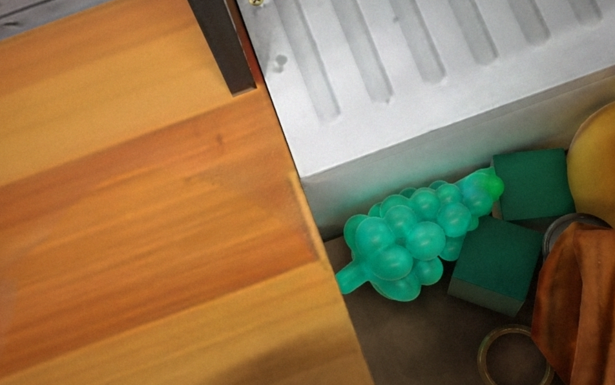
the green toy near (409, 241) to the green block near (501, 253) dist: 3.8 centimeters.
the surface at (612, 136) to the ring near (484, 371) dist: 10.5 centimeters.
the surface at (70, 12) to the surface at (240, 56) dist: 7.4 centimeters.
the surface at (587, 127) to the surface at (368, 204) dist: 9.3 centimeters.
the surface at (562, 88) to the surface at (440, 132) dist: 4.3 centimeters.
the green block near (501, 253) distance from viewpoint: 31.4 centimeters.
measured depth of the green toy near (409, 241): 30.8 centimeters.
